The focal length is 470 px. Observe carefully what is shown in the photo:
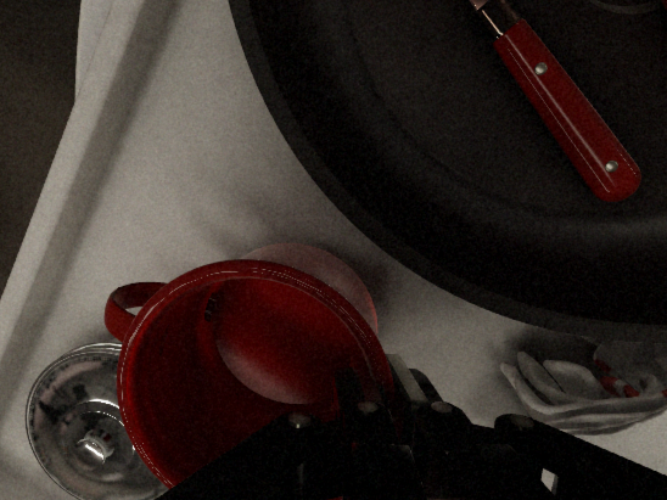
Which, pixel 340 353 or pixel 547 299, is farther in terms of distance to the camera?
pixel 340 353

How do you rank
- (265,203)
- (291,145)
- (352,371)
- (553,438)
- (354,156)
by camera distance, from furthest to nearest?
(265,203) → (354,156) → (291,145) → (352,371) → (553,438)

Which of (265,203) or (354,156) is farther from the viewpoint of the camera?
(265,203)

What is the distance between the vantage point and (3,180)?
100.6 cm

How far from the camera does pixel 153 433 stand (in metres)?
0.15

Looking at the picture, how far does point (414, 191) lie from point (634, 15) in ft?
0.36

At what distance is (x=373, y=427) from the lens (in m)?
0.11

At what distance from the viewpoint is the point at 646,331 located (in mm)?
178

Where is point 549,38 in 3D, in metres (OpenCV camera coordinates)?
(0.090, -0.089, 0.214)

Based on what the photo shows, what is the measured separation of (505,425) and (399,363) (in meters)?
0.04

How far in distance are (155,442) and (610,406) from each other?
0.17m

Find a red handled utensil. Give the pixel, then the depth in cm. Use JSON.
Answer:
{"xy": [516, 43], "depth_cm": 20.4}

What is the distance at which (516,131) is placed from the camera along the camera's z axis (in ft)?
0.73

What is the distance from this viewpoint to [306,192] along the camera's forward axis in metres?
0.24

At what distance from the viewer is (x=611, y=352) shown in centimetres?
22.7

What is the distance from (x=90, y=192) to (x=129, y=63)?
6.7 centimetres

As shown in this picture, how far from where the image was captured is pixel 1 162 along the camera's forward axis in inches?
39.35

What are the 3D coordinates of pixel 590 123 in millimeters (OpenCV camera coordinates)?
(105, -51, 208)
